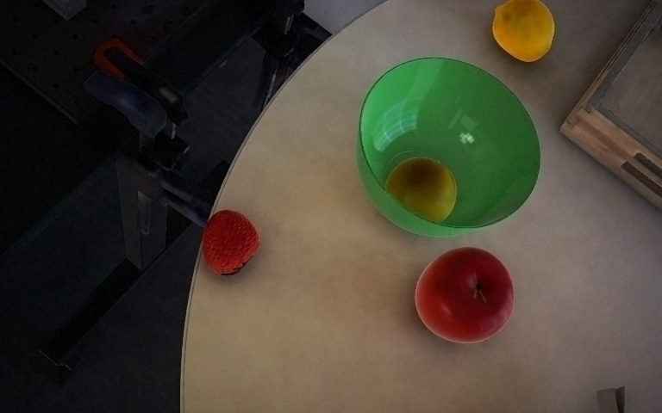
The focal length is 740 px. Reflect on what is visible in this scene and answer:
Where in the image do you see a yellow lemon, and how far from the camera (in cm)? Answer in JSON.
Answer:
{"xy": [535, 35], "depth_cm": 69.6}

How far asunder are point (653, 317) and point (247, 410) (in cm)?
37.3

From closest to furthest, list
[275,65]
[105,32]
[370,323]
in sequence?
[370,323]
[105,32]
[275,65]

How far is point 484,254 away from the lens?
0.568 m

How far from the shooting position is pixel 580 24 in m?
0.777

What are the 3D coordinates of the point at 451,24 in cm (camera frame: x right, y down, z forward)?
(12.1, -18.3, 73.9)

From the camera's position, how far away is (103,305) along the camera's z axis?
4.817 ft

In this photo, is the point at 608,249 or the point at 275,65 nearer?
the point at 608,249

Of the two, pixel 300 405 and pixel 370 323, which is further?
pixel 370 323

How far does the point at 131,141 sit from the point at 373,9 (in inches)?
10.56

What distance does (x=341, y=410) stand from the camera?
0.573 meters

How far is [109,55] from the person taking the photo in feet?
2.250

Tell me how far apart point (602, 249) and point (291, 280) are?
0.293 metres

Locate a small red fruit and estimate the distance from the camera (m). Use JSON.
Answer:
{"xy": [234, 241], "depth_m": 0.557}

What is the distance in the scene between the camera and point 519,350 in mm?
623

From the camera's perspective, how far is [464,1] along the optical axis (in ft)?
2.475

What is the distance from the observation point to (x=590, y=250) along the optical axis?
675 millimetres

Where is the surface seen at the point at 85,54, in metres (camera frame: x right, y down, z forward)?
(-0.234, -0.145, 0.702)

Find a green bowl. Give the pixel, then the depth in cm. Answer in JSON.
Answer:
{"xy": [435, 101], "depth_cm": 65.5}

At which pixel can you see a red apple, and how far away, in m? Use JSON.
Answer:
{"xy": [458, 305], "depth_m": 0.548}

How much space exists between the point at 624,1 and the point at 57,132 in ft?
1.990
